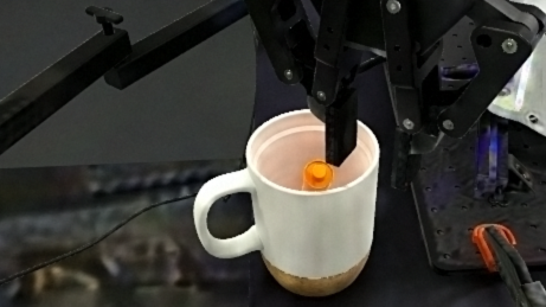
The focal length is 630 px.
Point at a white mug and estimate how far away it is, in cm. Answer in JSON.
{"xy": [331, 245], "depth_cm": 42.0}
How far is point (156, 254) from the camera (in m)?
1.470
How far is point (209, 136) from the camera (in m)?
1.788
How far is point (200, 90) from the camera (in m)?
1.954
